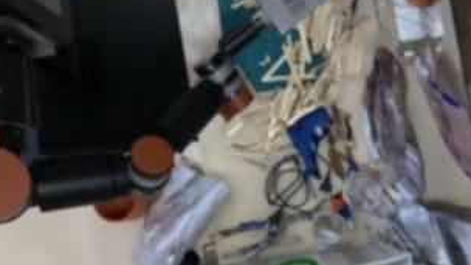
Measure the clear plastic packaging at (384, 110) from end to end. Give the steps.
Actual span ≈ 29.8 cm
Endpoints: (373, 58), (404, 198)
Apparent span = √((404 - 373)² + (198 - 58)²) = 143 px
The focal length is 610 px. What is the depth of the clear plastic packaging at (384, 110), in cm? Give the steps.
Distance = focal length × actual span / apparent span = 610 × 29.8 / 143 = 127.1 cm
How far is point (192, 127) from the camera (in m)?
1.222
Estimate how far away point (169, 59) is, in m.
1.887
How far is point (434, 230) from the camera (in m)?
1.325
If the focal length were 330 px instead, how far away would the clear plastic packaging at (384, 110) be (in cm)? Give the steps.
Distance = focal length × actual span / apparent span = 330 × 29.8 / 143 = 68.8 cm
